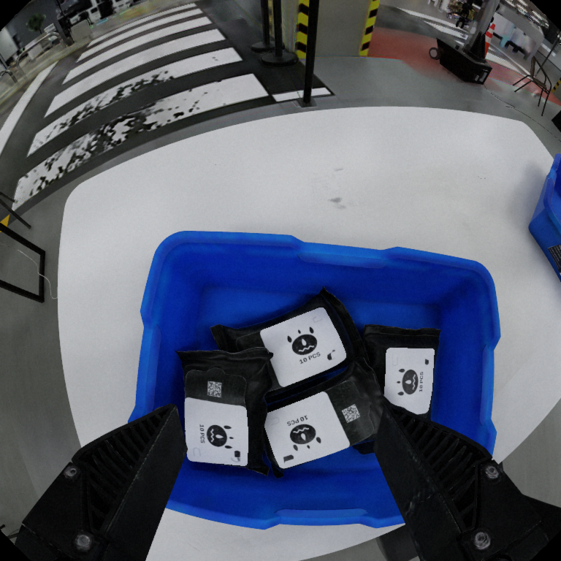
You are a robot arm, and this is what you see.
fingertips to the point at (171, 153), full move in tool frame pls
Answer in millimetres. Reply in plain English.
The fingertips will meet the point at (171, 153) after a gripper-frame move of 165 mm to the left, 208 mm up and 272 mm forward.
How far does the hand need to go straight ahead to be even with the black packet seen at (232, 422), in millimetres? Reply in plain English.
Around 71 mm to go.
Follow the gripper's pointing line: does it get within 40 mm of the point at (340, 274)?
no
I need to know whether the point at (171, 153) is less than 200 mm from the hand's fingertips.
no
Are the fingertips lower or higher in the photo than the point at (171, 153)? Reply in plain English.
In the photo, the fingertips appear lower than the point at (171, 153).
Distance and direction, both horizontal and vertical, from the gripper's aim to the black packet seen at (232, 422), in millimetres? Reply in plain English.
The move is 38 mm to the left and 68 mm down.
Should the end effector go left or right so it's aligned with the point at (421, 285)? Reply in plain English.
Right.
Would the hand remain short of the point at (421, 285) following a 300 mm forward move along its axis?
no
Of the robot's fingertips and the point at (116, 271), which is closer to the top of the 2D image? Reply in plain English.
The point at (116, 271) is nearer the top of the 2D image than the robot's fingertips.
